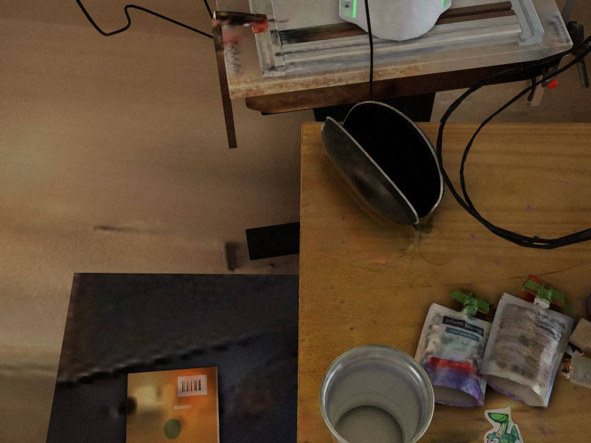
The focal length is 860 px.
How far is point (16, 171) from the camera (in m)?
2.15
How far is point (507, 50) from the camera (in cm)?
142.4
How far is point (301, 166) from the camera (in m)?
1.01
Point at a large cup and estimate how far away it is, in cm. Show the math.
Location: (369, 379)
Edges: (319, 393), (433, 393)
Apparent size = 433 - 319 = 114 px
Actual size ~ 9.8 cm
Depth = focal length * actual size / apparent size = 860 * 9.8 / 114 = 73.9 cm
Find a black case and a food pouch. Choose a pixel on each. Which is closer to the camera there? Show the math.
Black case: pixel (388, 145), depth ~ 101.2 cm
Food pouch: pixel (535, 338), depth ~ 87.0 cm
Comparison: 87.0 < 101.2
Closer: food pouch
